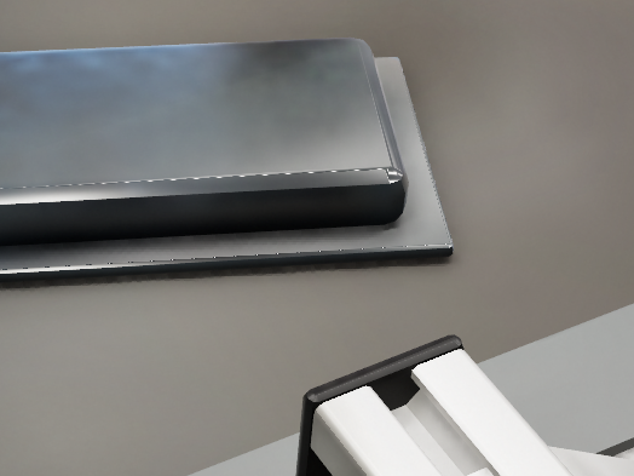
### If I drew a straight line from the surface at (180, 7) to the dark rectangular block at (15, 208), how long would it be? No need to be exact.
9 cm.

### distance the surface at (45, 401) and the surface at (472, 351)
No need to be exact.
8 cm.

### How far apart, point to point, are the surface at (288, 118) and the surface at (194, 340)? No need to be exact.
5 cm.

### the depth at the surface at (472, 351)? No need to be exact.
40 cm.

### Which of the surface at (180, 7) or the dark rectangular block at (15, 208) is the shorter distance from the camera?
The dark rectangular block at (15, 208).

### If I'm looking through this camera, how far away is the surface at (161, 307)? No need to be exact.
40 cm.

